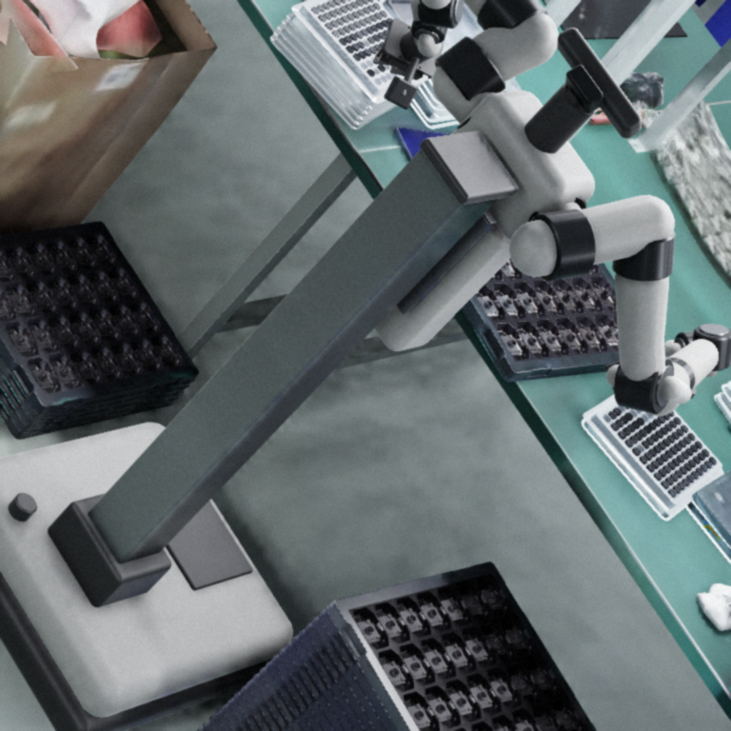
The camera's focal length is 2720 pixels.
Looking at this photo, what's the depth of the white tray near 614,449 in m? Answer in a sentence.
The white tray near 614,449 is at a depth of 4.43 metres.
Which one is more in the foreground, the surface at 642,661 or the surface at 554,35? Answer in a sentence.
Of the two, the surface at 642,661 and the surface at 554,35, the one nearest the camera is the surface at 554,35.
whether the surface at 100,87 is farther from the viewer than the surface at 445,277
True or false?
True
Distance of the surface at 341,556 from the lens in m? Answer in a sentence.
The surface at 341,556 has a depth from the camera of 5.10 metres.
